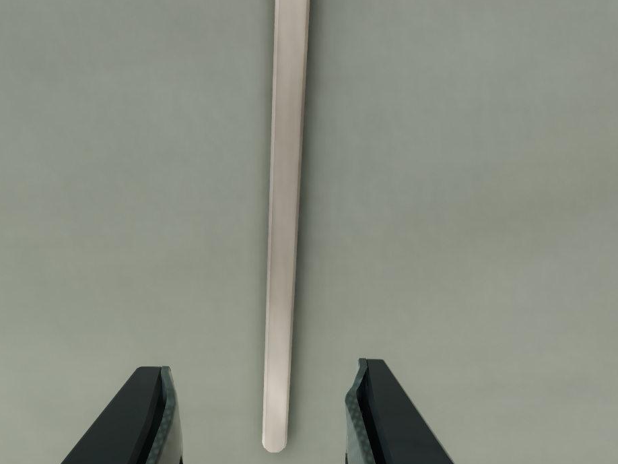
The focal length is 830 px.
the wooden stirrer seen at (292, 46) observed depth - 147 mm
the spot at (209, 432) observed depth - 203 mm
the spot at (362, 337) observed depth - 188 mm
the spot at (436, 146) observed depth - 161 mm
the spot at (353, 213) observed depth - 169 mm
